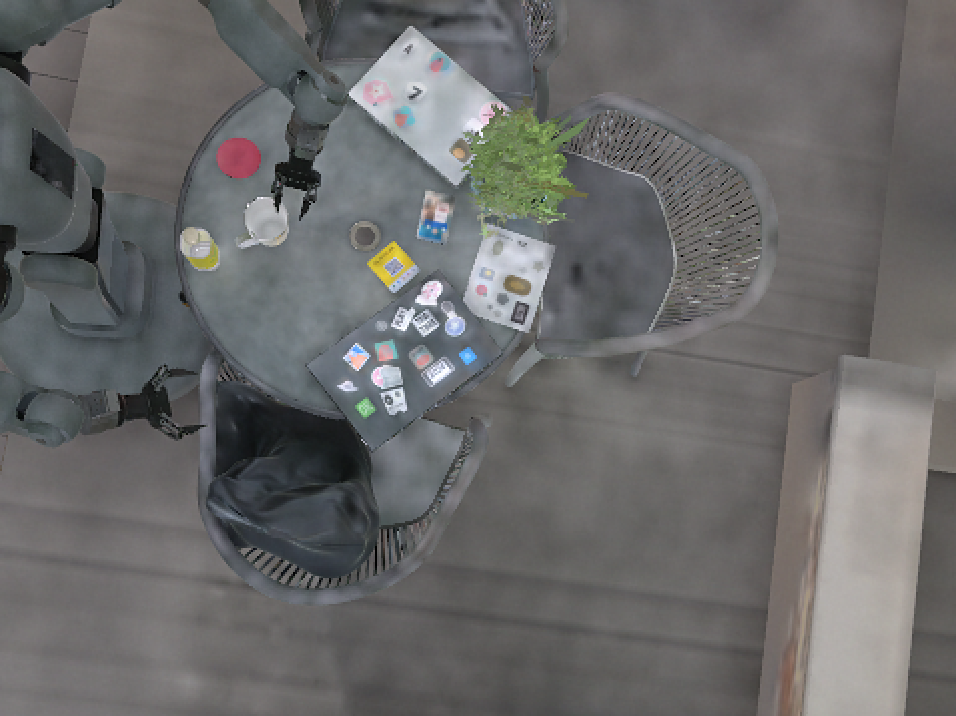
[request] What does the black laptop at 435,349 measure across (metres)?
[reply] 0.23 meters.
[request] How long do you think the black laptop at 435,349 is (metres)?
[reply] 0.36 meters.
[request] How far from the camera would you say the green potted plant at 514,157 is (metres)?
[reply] 2.17 meters.
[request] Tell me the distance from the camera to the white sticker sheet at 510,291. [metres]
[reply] 2.33 meters.
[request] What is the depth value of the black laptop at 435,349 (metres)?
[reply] 2.27 meters.
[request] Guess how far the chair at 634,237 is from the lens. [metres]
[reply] 2.71 meters.
